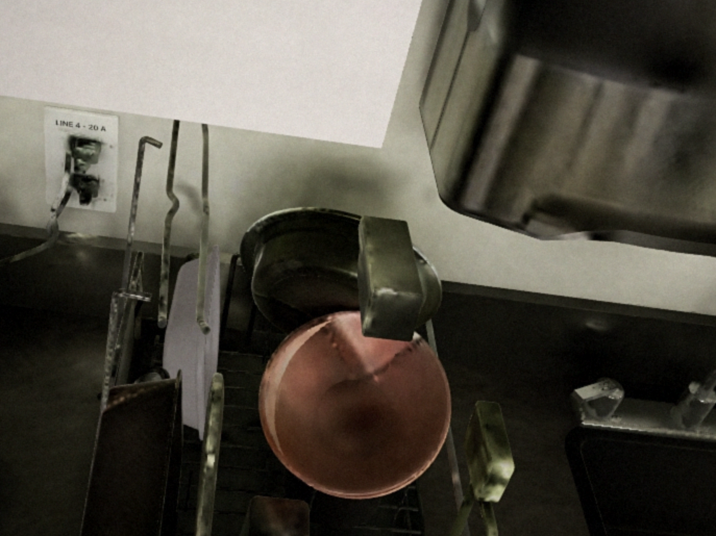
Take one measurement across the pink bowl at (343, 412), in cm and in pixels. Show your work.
True size ≈ 15.0 cm
Edge pixels: (264, 371), (442, 439)
Size in the image = √((442 − 264)² + (439 − 371)²) = 191 px
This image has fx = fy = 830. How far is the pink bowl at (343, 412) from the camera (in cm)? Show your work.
Distance from the camera = focal length × true size ÷ size in the image = 830 × 15.0 ÷ 191 = 65.2 cm
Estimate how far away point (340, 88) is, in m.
0.41
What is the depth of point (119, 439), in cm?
53.2
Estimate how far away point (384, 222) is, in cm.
52.6
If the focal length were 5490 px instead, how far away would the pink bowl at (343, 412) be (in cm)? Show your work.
Distance from the camera = focal length × true size ÷ size in the image = 5490 × 15.0 ÷ 191 = 431.2 cm
